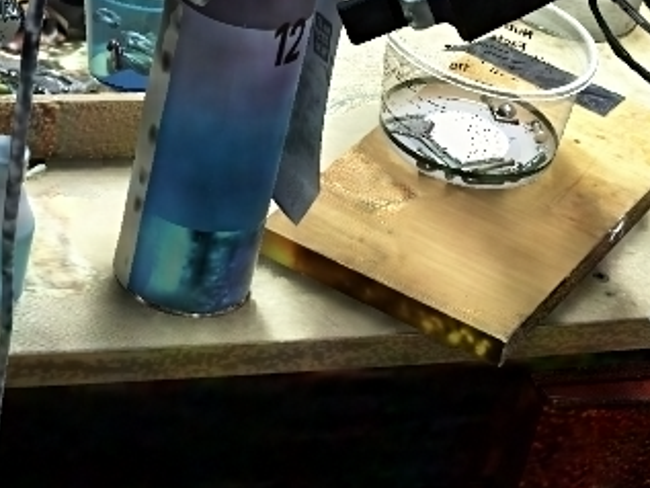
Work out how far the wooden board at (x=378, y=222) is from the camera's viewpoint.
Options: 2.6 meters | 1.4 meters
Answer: 1.4 meters
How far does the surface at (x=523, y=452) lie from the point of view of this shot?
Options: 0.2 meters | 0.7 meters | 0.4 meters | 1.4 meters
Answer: 1.4 meters
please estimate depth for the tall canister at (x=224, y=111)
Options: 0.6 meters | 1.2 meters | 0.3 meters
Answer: 1.2 meters
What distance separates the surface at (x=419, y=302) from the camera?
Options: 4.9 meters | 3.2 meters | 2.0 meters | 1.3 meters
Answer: 1.3 meters
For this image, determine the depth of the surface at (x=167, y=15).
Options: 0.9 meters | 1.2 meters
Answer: 1.2 meters
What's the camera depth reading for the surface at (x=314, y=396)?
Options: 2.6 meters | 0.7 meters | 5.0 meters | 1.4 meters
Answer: 1.4 meters
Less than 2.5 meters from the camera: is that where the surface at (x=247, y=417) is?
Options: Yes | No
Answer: Yes
